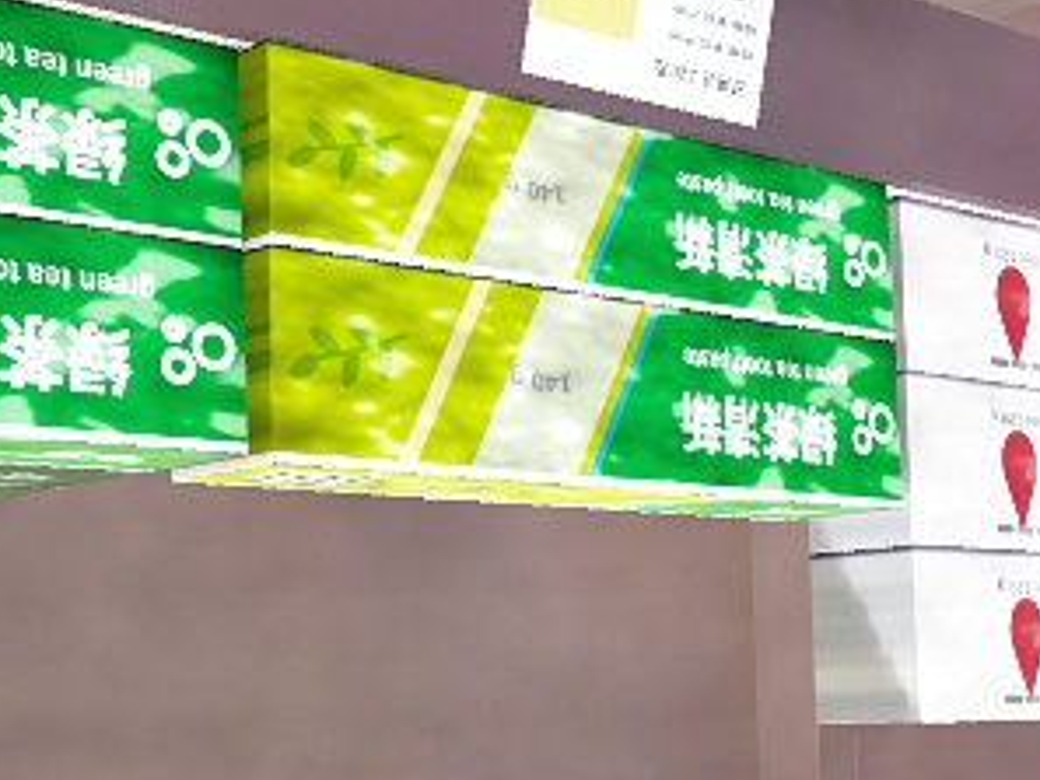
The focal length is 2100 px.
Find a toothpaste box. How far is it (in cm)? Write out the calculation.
Location: (968, 606)
Endpoints: (940, 546), (946, 720)
Apparent span = sqrt((946 - 940)**2 + (720 - 546)**2) = 174 px
True span ~ 5.0 cm
Depth = focal length * true span / apparent span = 2100 * 5.0 / 174 = 60.3 cm
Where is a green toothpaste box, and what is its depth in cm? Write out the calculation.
Location: (660, 386)
Endpoints: (536, 503), (550, 286)
Apparent span = sqrt((550 - 536)**2 + (503 - 286)**2) = 217 px
True span ~ 5.6 cm
Depth = focal length * true span / apparent span = 2100 * 5.6 / 217 = 54.2 cm
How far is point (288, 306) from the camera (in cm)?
45.5
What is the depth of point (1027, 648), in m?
0.635
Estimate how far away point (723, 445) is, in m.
0.543
